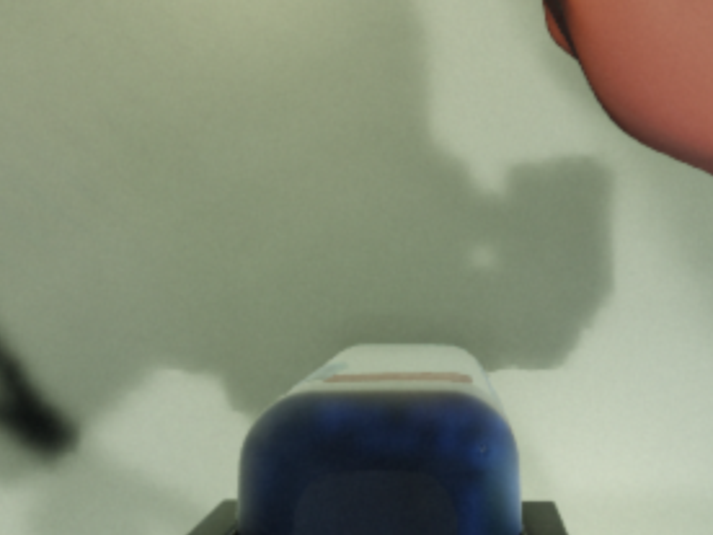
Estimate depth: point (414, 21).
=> 0.227 m
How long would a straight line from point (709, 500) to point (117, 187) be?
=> 0.157 m
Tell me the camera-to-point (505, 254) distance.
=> 0.224 m
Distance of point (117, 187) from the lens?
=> 0.233 m
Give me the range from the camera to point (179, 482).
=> 0.232 m
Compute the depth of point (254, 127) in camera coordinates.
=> 0.230 m
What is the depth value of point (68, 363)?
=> 0.234 m
